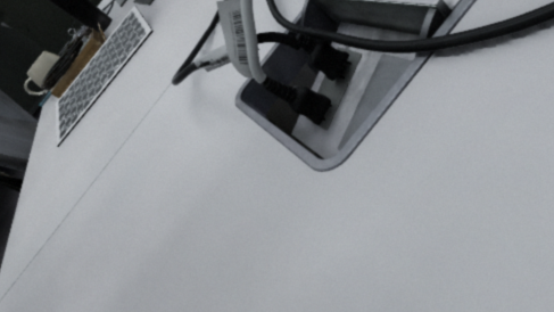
**Question:** Report the depth value at the flat rectangular panel near (x=89, y=89).
A. 78 centimeters B. 111 centimeters C. 39 centimeters D. 55 centimeters
**Answer:** A.

**Question:** Distance from the flat rectangular panel near (x=89, y=89) to the plug near (x=317, y=106)?
A. 34 centimeters B. 64 centimeters C. 9 centimeters D. 18 centimeters
**Answer:** B.

**Question:** what is distance of the plug near (x=317, y=106) to the camera
A. 31 centimeters B. 17 centimeters
**Answer:** A.

**Question:** What depth does the camera see the surface at (x=307, y=30) at?
A. 289 centimeters B. 63 centimeters C. 30 centimeters D. 135 centimeters
**Answer:** C.

**Question:** Find the depth of the surface at (x=245, y=238).
A. 24 centimeters B. 16 centimeters
**Answer:** A.

